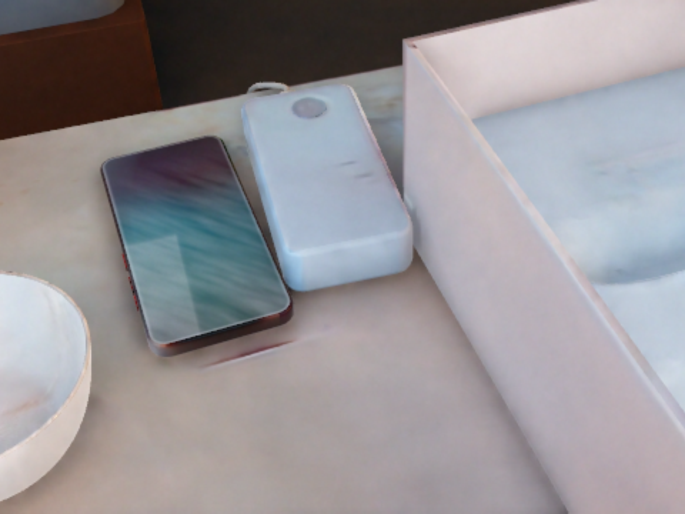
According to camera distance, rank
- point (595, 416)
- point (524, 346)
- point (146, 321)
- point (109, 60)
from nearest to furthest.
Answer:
1. point (595, 416)
2. point (524, 346)
3. point (146, 321)
4. point (109, 60)

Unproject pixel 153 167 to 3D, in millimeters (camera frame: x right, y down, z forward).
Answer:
(-113, -53, 623)

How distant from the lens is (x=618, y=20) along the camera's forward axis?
53.8 centimetres

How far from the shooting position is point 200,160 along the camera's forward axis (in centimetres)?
62.6

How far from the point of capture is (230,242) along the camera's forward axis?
0.571 meters

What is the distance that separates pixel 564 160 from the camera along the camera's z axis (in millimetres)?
519

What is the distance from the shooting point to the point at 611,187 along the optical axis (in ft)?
1.650

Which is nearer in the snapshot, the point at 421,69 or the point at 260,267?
the point at 421,69

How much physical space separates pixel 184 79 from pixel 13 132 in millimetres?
399

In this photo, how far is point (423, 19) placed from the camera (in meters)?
2.158

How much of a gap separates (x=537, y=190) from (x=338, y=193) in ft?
0.379

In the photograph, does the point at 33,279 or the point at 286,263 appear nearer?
the point at 33,279

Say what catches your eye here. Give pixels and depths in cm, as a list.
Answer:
- smartphone (176, 256): 56.5 cm
- white power bank (313, 137): 60.4 cm

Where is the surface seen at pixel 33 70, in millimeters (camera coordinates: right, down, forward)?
(-501, -302, 1686)

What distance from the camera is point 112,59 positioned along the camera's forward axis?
1710 millimetres

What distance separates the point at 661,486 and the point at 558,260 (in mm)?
90

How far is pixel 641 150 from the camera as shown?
52.3 centimetres

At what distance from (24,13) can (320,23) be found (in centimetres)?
70.1
